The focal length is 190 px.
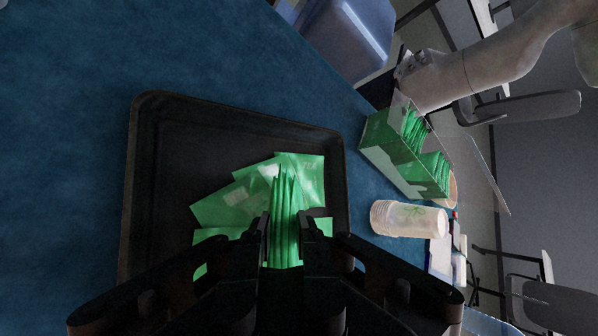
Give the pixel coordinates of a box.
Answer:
(451, 170)

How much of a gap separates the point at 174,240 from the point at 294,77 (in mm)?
287

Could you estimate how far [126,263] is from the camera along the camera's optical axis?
0.147 metres

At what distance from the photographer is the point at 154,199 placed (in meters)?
0.186

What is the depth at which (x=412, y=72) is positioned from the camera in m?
0.502

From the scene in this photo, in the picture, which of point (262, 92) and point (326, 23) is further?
point (326, 23)

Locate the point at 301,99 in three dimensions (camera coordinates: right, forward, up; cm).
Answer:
(0.5, 31.7, 11.7)

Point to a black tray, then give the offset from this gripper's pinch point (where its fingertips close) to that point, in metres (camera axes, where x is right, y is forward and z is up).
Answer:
(167,127), offset (-0.130, 0.051, 0.089)

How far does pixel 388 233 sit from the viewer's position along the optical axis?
0.368m

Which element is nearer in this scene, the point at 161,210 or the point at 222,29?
the point at 161,210

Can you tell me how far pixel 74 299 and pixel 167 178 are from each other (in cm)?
11.6

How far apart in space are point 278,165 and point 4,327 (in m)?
0.251

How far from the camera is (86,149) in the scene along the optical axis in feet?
0.542

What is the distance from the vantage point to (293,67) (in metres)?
0.314

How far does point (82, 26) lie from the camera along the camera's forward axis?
0.173 m

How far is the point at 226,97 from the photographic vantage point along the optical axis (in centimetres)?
24.3

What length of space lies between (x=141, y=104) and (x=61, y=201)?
103mm

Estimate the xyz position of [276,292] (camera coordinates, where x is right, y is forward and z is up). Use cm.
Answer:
(-0.8, 6.7, -4.5)

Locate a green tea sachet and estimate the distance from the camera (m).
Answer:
(230, 202), 0.220 m
